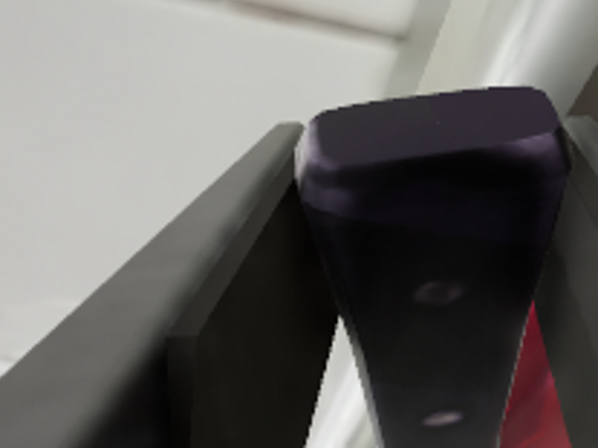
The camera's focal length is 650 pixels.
From where the picture was taken, the spot at pixel (443, 345) is about 0.08 metres away.
The black handled knife seen at (437, 177) has a depth from the camera of 0.06 metres.
Seen from the camera, the spot at pixel (463, 192) lies at a depth of 0.06 metres.
